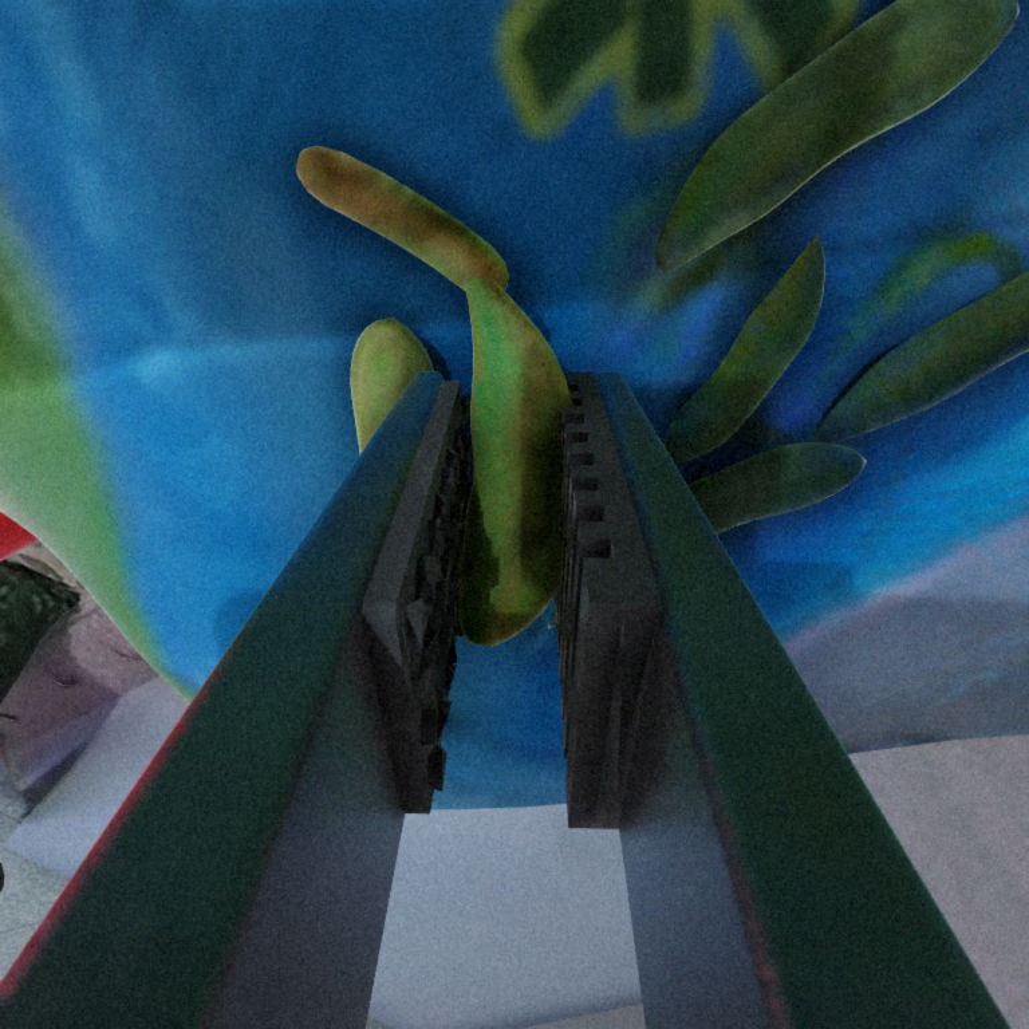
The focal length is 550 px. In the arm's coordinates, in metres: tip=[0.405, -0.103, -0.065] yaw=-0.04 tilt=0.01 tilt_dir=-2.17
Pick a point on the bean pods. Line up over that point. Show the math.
Bean pods: at (858, 83)
Going straight down, the gripper lands at: (519, 411)
Offset right in the picture ≈ 0.038 m
Offset up in the picture ≈ 0.039 m
Picture right, in the arm's axes = (cos(yaw), sin(yaw)) = (cos(-0.04), sin(-0.04)) = (0.999, -0.040)
Picture up, in the arm's axes = (-sin(yaw), cos(yaw)) = (0.040, 0.999)
Move = offset right · picture right + offset up · picture up = 0.038 · (0.999, -0.040) + 0.039 · (0.040, 0.999) = (0.040, 0.037) m
Target = tip + move = (0.405, -0.103) + (0.040, 0.037) = (0.445, -0.066) m
Distance to move = √(0.040² + 0.037²) = 0.054 m
Already lined up (within 0.02 m)? 0.054 ≥ 0.02, so no
